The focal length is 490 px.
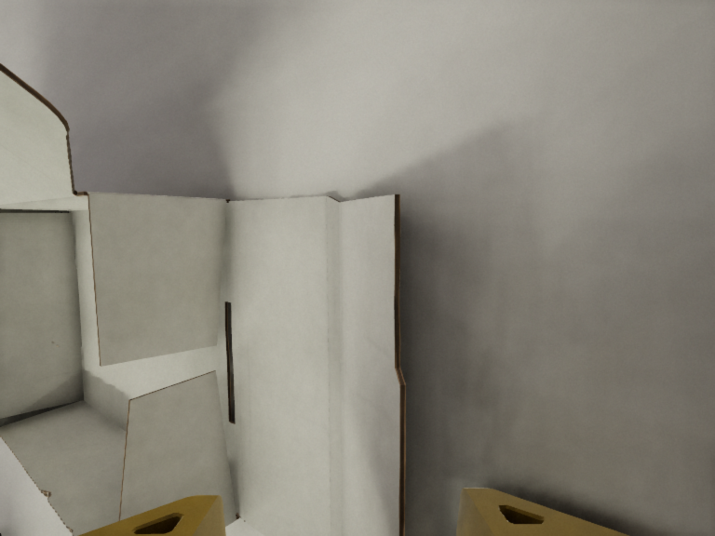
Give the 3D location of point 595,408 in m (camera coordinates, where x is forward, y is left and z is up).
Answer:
(0.078, -0.038, -0.022)

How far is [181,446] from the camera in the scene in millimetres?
140

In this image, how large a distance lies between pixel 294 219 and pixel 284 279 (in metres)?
0.017

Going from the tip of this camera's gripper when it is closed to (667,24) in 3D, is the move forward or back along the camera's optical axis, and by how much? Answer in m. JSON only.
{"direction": "back", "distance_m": 0.019}

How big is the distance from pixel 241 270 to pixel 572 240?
0.093 meters

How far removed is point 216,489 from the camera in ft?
0.486

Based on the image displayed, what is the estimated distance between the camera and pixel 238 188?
0.144 metres

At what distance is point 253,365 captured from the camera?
14.2 centimetres

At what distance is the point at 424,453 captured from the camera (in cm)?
10.3

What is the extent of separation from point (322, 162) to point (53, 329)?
0.195 meters

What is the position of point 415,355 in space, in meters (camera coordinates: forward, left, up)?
(0.103, -0.012, -0.018)

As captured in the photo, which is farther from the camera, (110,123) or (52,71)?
(52,71)

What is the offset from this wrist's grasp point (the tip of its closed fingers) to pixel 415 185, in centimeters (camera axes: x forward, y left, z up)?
(1.3, -1.5, 6.0)

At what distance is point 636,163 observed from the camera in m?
0.072

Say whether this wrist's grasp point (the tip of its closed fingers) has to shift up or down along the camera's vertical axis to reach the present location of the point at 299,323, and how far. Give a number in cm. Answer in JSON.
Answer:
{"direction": "up", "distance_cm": 3.0}

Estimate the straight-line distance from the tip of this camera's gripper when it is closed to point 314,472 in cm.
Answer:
4.2

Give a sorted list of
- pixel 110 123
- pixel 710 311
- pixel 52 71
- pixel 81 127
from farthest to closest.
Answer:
pixel 52 71
pixel 81 127
pixel 110 123
pixel 710 311

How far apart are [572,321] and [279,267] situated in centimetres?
7.6

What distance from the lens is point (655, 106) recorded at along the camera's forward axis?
0.069m

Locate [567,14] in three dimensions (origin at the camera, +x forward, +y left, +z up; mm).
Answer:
(77, -33, 40)

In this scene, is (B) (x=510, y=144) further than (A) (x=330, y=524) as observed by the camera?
No

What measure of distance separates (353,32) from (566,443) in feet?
0.303

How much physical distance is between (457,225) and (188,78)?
0.112 meters

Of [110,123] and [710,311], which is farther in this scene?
[110,123]

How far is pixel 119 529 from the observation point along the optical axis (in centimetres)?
6.9

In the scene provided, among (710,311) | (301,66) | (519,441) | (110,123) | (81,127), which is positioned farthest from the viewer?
(81,127)

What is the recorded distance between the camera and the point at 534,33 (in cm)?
8.0
